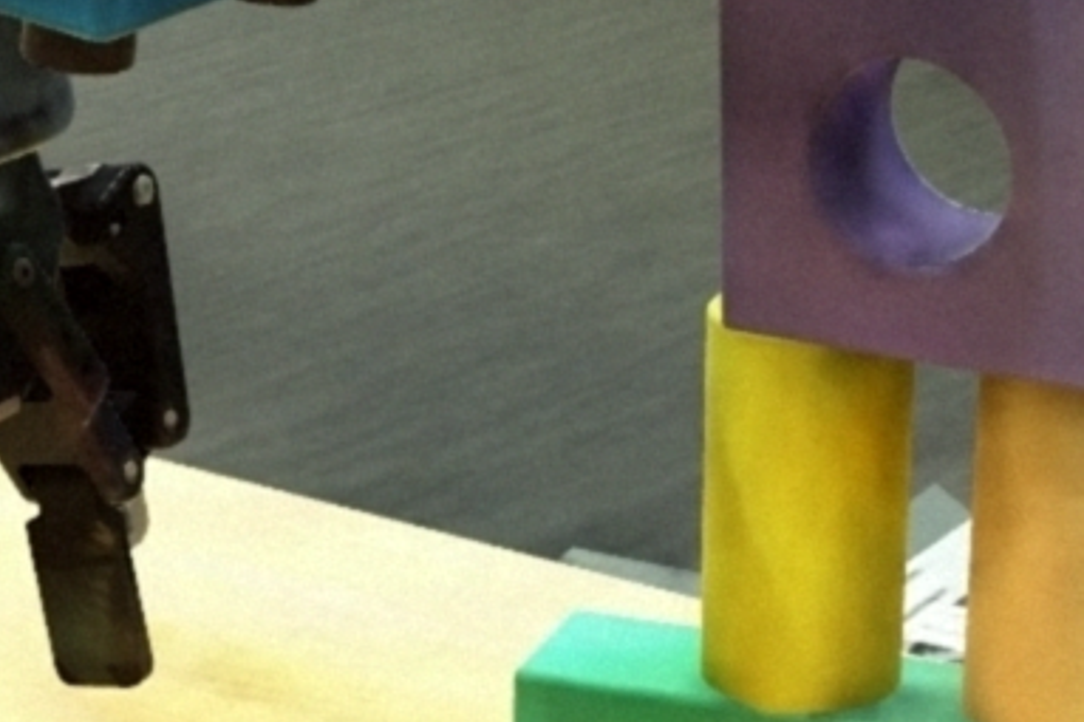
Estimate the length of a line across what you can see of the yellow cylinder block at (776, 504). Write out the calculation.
Physical size ~ 3.7 cm
Endpoints: (704, 503), (907, 507)
Apparent size = sqrt((907 - 704)**2 + (507 - 503)**2) = 203 px
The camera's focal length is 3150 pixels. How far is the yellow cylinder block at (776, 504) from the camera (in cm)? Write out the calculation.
Depth = focal length * physical size / apparent size = 3150 * 3.7 / 203 = 57.4 cm
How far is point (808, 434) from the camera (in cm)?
57.6
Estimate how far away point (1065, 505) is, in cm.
55.9
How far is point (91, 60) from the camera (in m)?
0.518
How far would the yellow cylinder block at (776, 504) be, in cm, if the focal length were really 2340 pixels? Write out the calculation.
Depth = focal length * physical size / apparent size = 2340 * 3.7 / 203 = 42.7 cm
